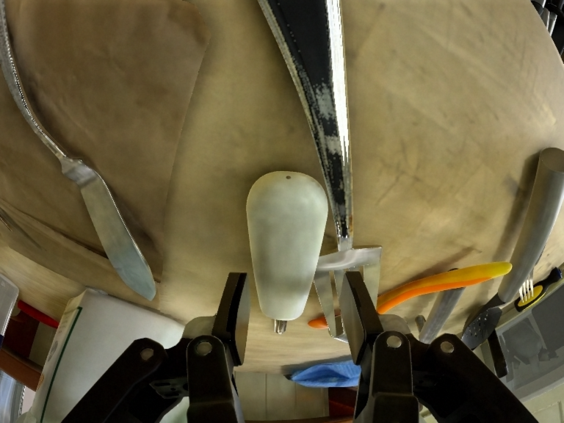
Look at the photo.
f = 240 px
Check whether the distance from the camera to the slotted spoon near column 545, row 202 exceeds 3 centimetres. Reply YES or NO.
YES
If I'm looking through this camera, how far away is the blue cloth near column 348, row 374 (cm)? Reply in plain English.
The blue cloth near column 348, row 374 has a depth from the camera of 34.2 centimetres.
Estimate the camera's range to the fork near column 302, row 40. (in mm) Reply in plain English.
The fork near column 302, row 40 is at a depth of 49 millimetres.
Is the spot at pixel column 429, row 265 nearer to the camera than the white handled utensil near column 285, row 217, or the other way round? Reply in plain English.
In this photo, of the white handled utensil near column 285, row 217 and the spot at pixel column 429, row 265, the one closer to the camera is the white handled utensil near column 285, row 217.
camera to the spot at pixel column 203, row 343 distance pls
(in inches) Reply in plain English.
Relative to the camera, the spot at pixel column 203, row 343 sits at a depth of 2.5 inches.
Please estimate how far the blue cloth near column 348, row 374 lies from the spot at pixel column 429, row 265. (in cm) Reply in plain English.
Between the blue cloth near column 348, row 374 and the spot at pixel column 429, row 265, the distance is 32.0 centimetres.
